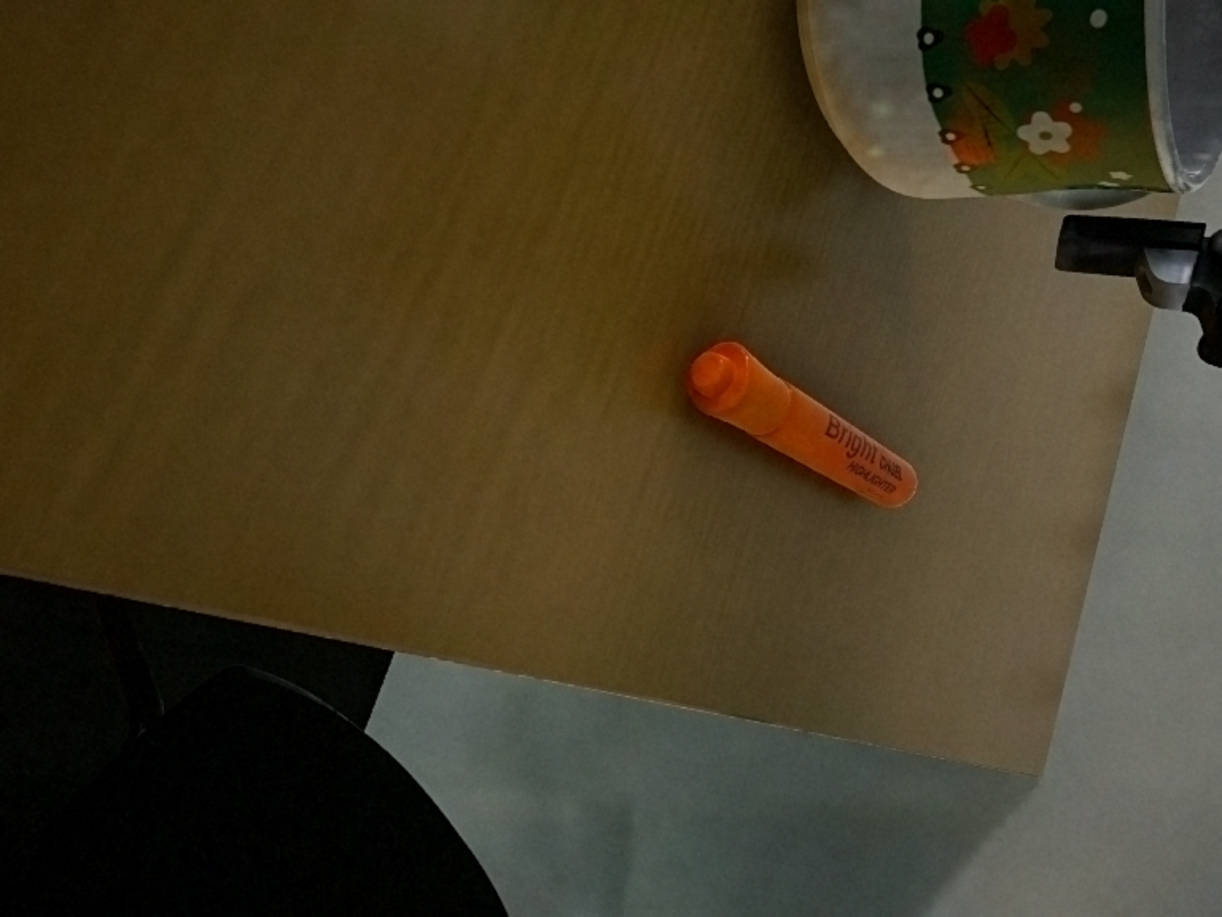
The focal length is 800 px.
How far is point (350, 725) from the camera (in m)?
0.46
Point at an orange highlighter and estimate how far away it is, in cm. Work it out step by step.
Position in the image: (882, 475)
Edge pixels: (823, 474), (852, 425)
Span in the image = √((852 − 823)² + (474 − 425)²) = 57 px
True span ≈ 1.7 cm
Depth = focal length × true span / span in the image = 800 × 1.7 / 57 = 23.9 cm
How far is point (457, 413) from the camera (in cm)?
16.0
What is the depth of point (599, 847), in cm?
74.3
